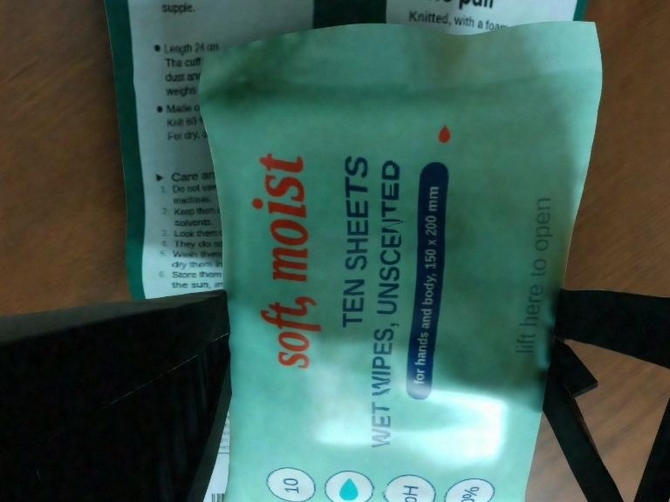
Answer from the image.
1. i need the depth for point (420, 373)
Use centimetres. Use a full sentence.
Relative to the camera, point (420, 373) sits at a depth of 7.0 cm.
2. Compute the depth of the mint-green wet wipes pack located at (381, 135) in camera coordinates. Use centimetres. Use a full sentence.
Along the camera's viewing axis, the mint-green wet wipes pack located at (381, 135) is 6.1 cm out.
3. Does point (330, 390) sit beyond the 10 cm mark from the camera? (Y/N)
N
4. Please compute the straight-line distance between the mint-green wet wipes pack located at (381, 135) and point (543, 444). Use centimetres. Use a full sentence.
The distance of the mint-green wet wipes pack located at (381, 135) from point (543, 444) is about 16.2 cm.
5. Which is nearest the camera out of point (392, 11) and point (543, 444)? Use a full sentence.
Comparing point (392, 11) and point (543, 444), the smaller distance from the camera belongs to point (392, 11).
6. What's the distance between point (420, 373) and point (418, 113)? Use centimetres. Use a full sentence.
The actual distance between point (420, 373) and point (418, 113) is close to 5.2 cm.
